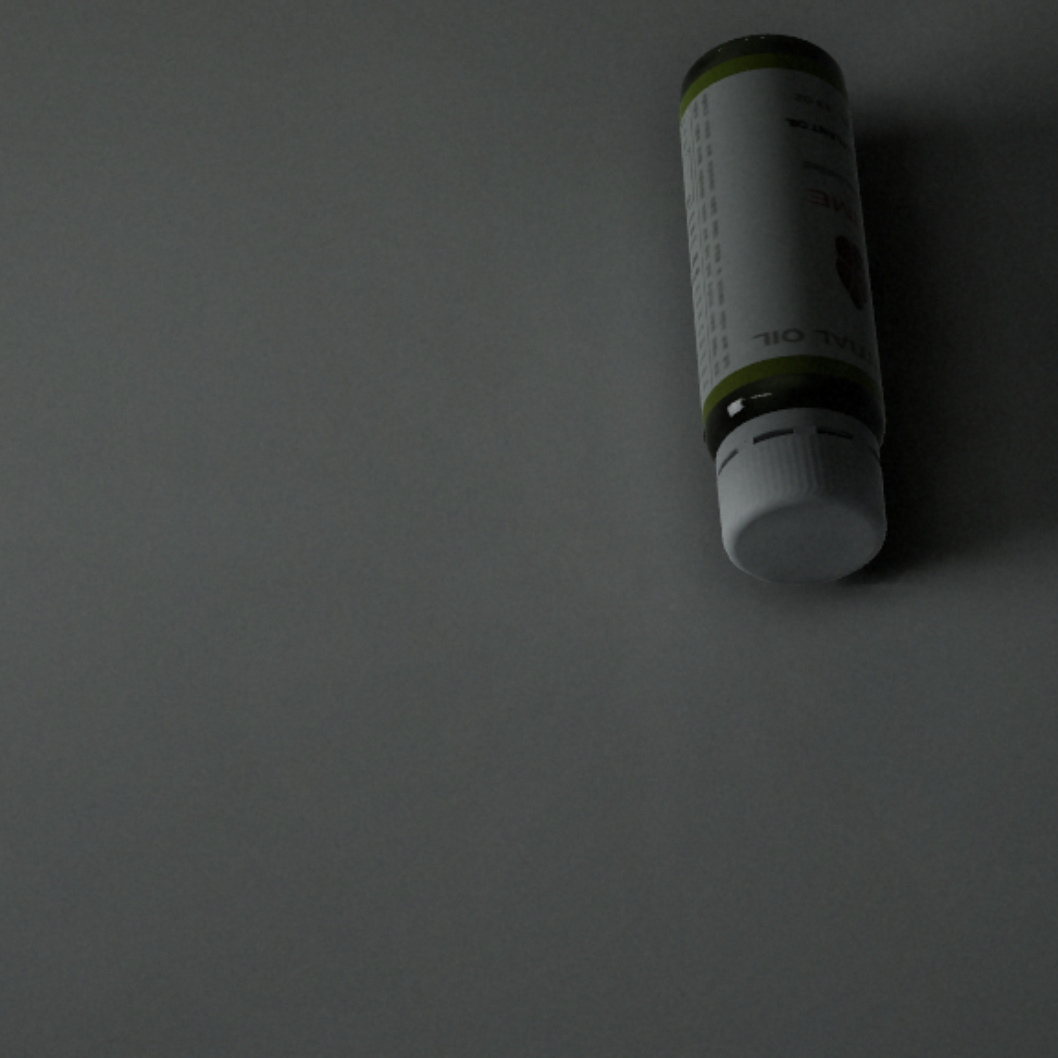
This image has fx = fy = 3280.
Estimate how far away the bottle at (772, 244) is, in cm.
43.1
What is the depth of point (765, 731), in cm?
41.8
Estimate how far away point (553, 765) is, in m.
0.420
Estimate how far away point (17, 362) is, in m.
0.472
